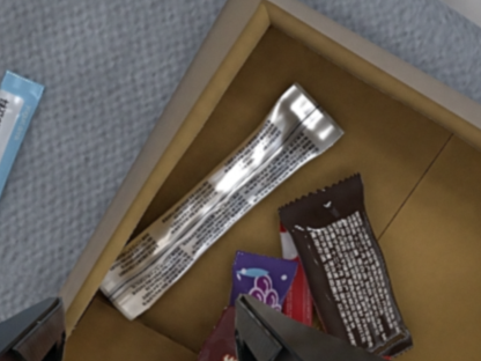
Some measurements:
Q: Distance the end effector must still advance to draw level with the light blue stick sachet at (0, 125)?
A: Around 16.0 centimeters forward.
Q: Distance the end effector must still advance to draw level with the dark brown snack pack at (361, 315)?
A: Around 11.1 centimeters forward.
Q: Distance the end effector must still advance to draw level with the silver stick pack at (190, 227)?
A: Around 12.2 centimeters forward.
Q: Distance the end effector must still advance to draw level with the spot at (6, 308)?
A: Around 16.2 centimeters forward.
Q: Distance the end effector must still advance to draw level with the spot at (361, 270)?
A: Around 11.6 centimeters forward.
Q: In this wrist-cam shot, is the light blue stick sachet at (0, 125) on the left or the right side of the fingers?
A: Pretty sure it's left.
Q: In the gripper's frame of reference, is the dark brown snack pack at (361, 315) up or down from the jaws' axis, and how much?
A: Shift 7.0 centimeters down.
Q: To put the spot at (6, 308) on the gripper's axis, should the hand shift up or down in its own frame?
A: In gripper coordinates, pointing straight at the spot at (6, 308) requires the gripper to move down.
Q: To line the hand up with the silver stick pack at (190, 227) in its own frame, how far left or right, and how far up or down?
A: Move the gripper 1.8 centimeters right and 2.4 centimeters down.
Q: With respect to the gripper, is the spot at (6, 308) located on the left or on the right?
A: Pretty sure it's left.
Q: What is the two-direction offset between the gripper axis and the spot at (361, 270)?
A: In the end effector's frame, pointing the fingers straight at the spot at (361, 270) calls for a shift of 10.9 centimeters right and 4.6 centimeters down.
